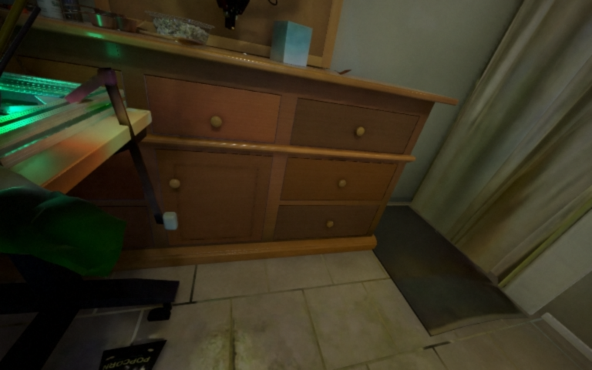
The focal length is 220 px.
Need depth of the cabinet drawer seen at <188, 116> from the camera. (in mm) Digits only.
716
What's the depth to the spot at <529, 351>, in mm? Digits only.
947
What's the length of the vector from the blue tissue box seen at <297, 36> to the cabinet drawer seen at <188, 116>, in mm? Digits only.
493
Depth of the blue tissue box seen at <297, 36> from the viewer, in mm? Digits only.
818
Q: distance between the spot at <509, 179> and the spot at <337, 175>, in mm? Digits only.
1004
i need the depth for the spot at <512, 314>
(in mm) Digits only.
1090
